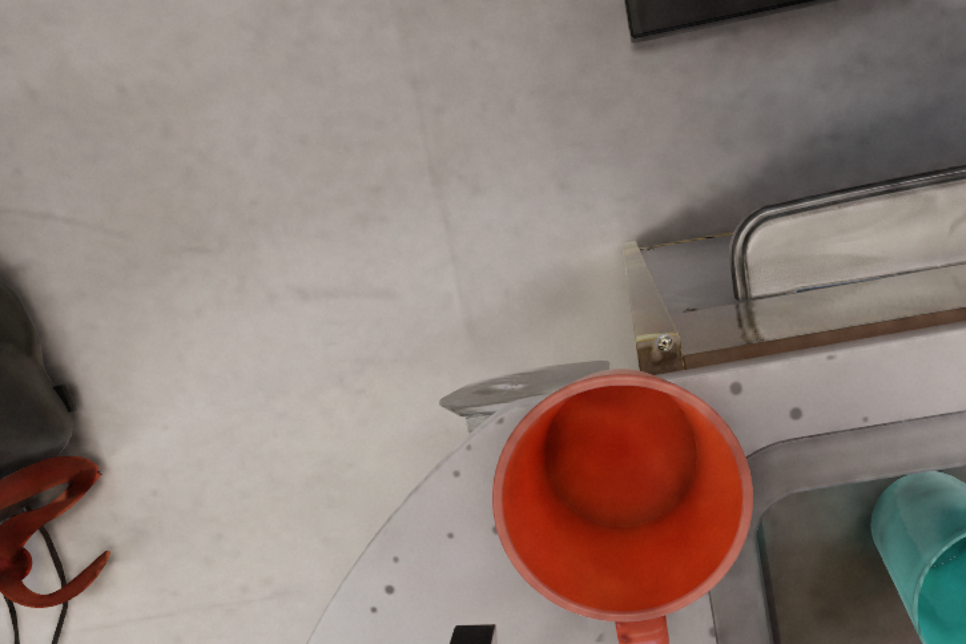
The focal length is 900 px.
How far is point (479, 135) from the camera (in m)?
0.759
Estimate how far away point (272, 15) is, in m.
0.740
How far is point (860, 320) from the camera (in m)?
0.251
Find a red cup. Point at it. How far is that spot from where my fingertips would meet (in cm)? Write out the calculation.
Where the fingertips would meet: at (729, 626), depth ~ 16.8 cm
Red cup: at (623, 469), depth ~ 24.0 cm
Forward = object depth - fingertip depth = 24.0 - 16.8 = 7.2 cm
Right of the fingertips ~ -1.7 cm
Down from the fingertips ~ -2.6 cm
Total distance = sqrt(forward**2 + right**2 + down**2) = sqrt(7.2**2 + (-1.7)**2 + (-2.6)**2) = 7.8 cm
